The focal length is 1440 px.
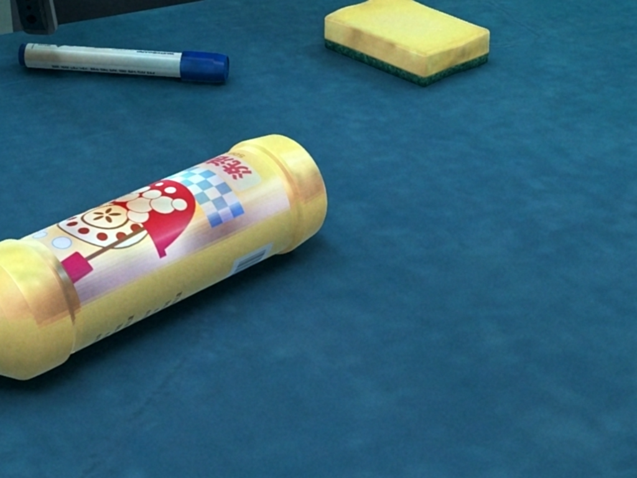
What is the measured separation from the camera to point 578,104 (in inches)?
36.03

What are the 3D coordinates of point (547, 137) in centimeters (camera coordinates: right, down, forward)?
(13.9, -6.2, 87.3)

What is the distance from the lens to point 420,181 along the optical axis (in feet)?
2.692

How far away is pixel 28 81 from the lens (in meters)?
0.931

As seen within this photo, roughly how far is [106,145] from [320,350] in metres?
0.245

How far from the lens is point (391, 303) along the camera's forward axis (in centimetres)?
70.9

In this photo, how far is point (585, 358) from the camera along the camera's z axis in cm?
67.1

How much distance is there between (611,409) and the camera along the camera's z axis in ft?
2.090

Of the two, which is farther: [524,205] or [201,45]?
[201,45]

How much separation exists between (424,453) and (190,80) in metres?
0.399

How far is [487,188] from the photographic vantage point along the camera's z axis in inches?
32.05

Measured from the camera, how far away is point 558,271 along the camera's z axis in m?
0.738

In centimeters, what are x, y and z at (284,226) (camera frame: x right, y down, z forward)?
(-1.7, -0.6, 71.1)

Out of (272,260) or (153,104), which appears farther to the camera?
(153,104)

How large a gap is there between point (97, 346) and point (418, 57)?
346 millimetres

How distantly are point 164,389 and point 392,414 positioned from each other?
103 mm

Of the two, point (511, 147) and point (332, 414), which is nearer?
point (332, 414)
